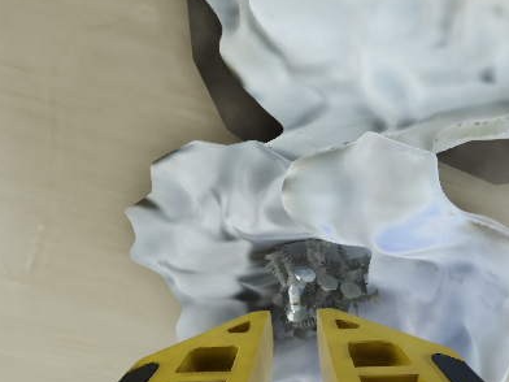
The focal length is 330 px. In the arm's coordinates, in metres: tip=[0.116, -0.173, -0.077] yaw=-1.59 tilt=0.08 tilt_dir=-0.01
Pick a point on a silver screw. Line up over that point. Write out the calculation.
Silver screw: at (292, 315)
Spot straight below the gripper: (294, 300)
Offset right in the picture: about -0.001 m
Offset up in the picture: about -0.007 m
Picture right, in the arm's axes = (cos(yaw), sin(yaw)) = (cos(-1.59), sin(-1.59)) = (-0.019, -1.000)
Picture up, in the arm's axes = (-sin(yaw), cos(yaw)) = (1.000, -0.019)
Move = offset right * picture right + offset up * picture up = -0.001 * (-0.019, -1.000) + (-0.007) * (1.000, -0.019) = (-0.007, 0.001) m
Goal = tip + move = (0.116, -0.173) + (-0.007, 0.001) = (0.109, -0.172) m
Distance to move = sqrt((-0.007)^2 + 0.001^2) = 0.007 m
Lined up already (within 0.02 m)? 0.007 < 0.02, so yes
